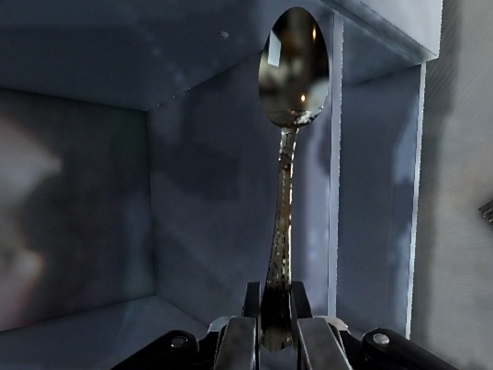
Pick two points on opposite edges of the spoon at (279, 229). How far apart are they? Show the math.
Physical span ≈ 15.2 cm
Edges: (269, 350), (300, 7)
Span in pixels = sqrt((300 - 269)^2 + (350 - 7)^2) = 344 px
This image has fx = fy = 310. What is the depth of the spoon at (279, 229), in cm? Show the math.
Distance from the camera = focal length * physical span / span in pixels = 310 * 15.2 / 344 = 13.7 cm
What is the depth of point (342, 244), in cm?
30.9
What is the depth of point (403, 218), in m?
0.26
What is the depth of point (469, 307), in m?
0.29
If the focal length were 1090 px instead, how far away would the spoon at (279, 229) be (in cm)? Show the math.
Distance from the camera = focal length * physical span / span in pixels = 1090 * 15.2 / 344 = 48.2 cm
